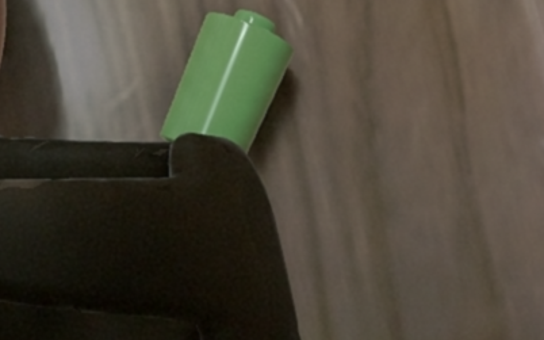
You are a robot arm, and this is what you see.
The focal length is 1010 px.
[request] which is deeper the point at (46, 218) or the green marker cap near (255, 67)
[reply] the green marker cap near (255, 67)
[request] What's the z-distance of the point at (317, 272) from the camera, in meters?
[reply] around 0.189 m
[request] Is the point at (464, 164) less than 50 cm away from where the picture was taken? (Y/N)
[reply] Y
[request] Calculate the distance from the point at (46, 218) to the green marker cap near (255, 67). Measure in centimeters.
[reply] around 11.6 cm
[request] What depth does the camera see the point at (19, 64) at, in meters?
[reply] around 0.188 m
